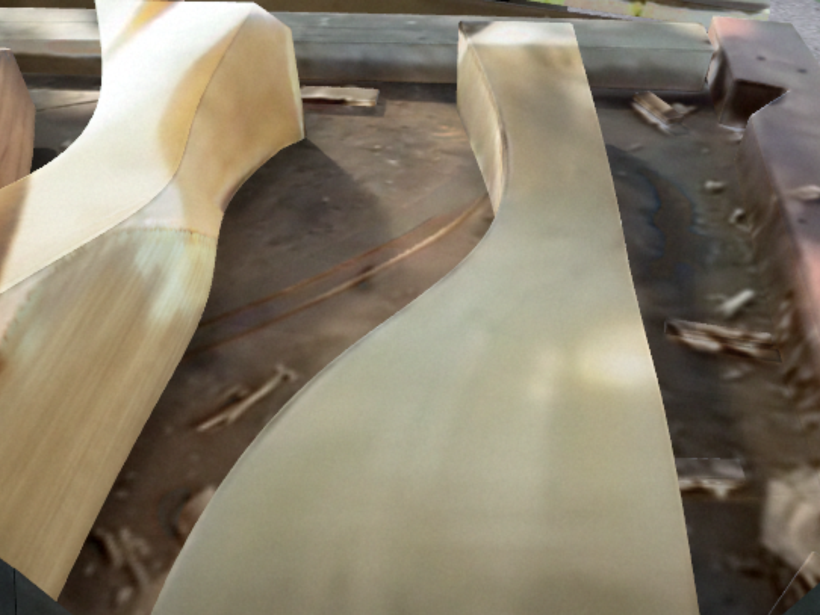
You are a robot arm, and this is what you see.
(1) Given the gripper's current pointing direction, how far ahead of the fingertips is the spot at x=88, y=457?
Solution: 5.0 cm
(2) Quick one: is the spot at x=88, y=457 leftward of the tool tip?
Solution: yes
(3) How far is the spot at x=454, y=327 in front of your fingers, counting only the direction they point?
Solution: 3.1 cm
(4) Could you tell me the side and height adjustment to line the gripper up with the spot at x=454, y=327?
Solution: right 0.4 cm and up 3.7 cm
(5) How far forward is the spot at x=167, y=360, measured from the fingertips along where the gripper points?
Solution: 8.2 cm
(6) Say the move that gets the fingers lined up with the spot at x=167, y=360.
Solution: left 6.6 cm and up 2.9 cm
